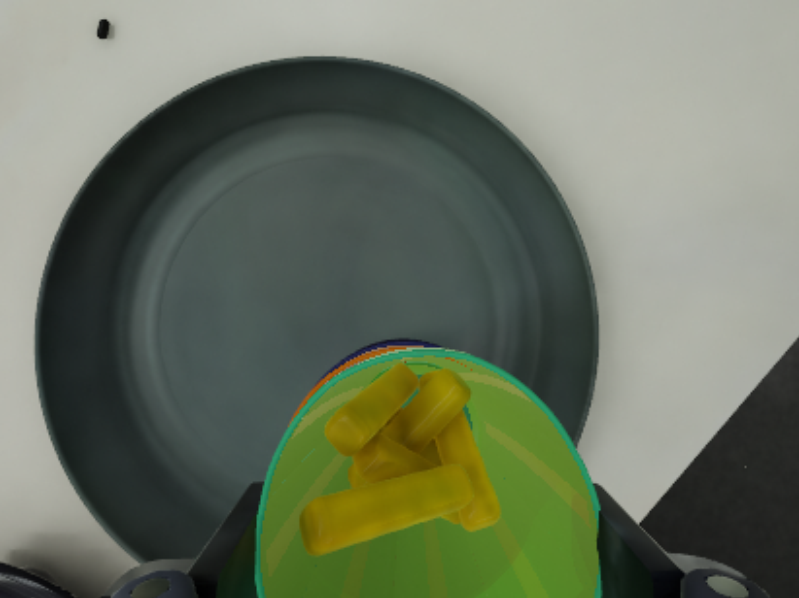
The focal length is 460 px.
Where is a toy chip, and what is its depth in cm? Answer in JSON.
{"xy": [432, 496], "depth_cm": 12.5}
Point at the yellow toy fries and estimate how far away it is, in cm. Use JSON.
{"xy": [459, 435], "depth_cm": 14.9}
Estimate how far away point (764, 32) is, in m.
0.26
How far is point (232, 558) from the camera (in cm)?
8.1
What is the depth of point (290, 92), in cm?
22.7
